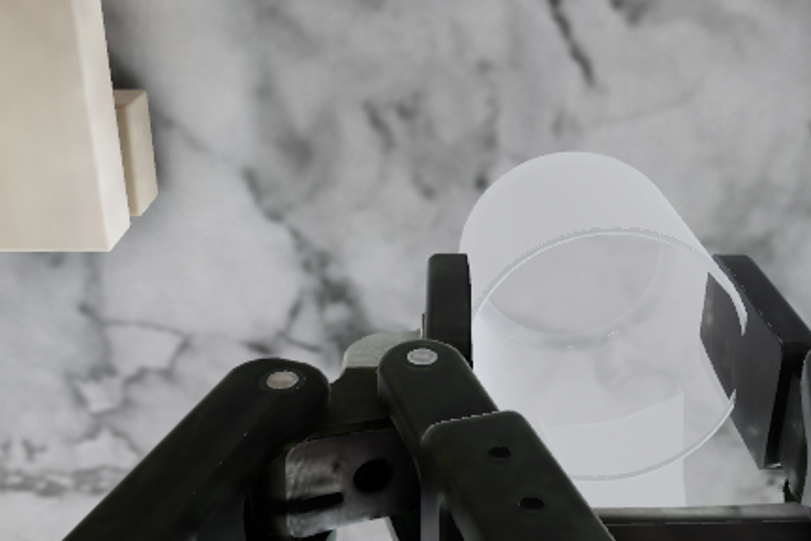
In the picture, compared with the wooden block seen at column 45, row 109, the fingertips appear lower.
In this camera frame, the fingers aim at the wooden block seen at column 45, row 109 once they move up.
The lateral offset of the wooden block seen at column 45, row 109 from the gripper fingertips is 0.102 metres left.
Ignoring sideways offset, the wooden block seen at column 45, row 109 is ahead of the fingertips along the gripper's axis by 0.020 metres.
